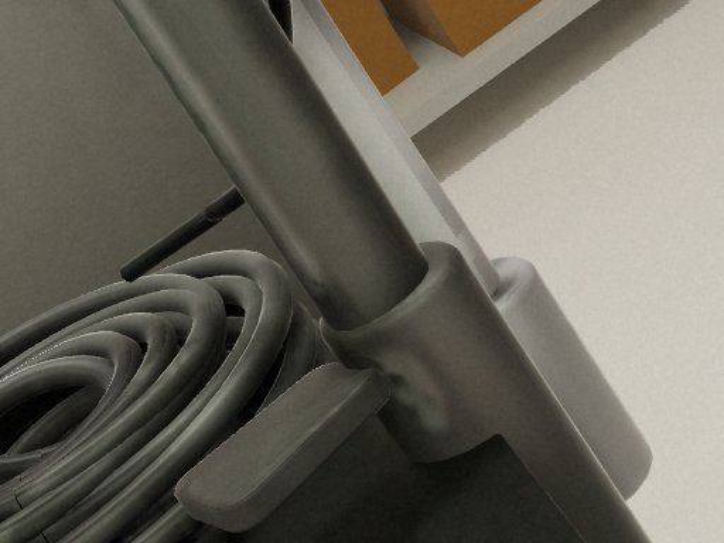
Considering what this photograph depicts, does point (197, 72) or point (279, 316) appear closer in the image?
point (197, 72)

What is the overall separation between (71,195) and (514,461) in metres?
0.358

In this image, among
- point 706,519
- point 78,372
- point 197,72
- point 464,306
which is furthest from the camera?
point 706,519

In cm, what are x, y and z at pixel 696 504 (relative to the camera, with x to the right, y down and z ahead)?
(27.9, 19.4, 187.0)

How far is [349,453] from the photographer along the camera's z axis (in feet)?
1.498

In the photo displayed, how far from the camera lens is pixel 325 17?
0.446 meters

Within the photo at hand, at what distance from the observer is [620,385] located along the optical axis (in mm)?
2110

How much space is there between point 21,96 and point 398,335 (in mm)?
525

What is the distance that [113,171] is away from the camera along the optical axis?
0.739m

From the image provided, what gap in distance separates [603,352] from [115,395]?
1.726 metres

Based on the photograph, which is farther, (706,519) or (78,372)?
(706,519)

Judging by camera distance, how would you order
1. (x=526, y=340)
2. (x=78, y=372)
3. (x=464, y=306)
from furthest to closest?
(x=78, y=372) > (x=526, y=340) > (x=464, y=306)

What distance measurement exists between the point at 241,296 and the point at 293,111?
4.49 inches

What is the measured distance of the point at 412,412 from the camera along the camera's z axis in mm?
426

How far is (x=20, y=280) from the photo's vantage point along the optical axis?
69.5 centimetres

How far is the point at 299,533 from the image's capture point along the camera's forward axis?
1.441 feet

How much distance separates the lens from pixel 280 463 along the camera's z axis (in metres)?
0.407

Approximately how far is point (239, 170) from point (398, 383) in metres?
0.052

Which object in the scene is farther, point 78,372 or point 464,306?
point 78,372

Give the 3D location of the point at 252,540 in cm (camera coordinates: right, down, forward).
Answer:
(-2.2, 5.4, 44.9)

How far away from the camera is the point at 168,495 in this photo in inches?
17.97

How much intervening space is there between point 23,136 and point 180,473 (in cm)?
42.4

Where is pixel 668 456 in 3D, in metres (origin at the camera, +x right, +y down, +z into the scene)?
(0.267, 0.161, 1.958)
